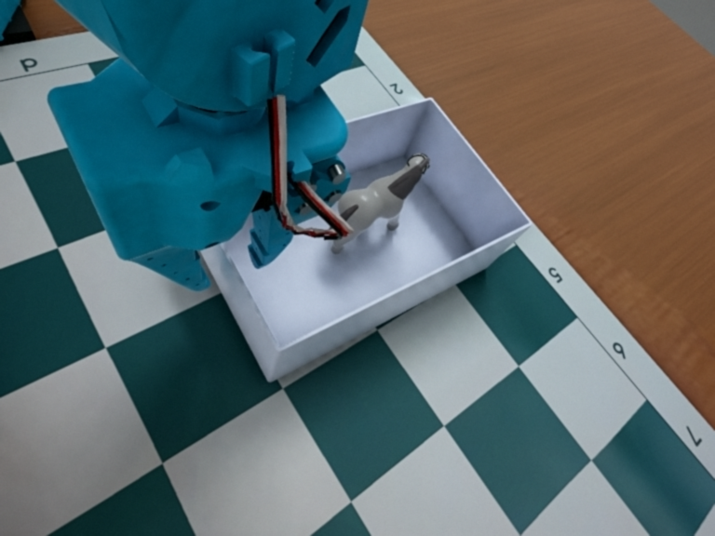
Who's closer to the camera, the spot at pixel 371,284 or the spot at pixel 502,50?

The spot at pixel 371,284

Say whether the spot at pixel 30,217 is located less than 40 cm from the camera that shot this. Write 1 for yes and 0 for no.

1

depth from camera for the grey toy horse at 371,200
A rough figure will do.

22 cm

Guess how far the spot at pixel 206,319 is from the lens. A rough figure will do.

22 cm

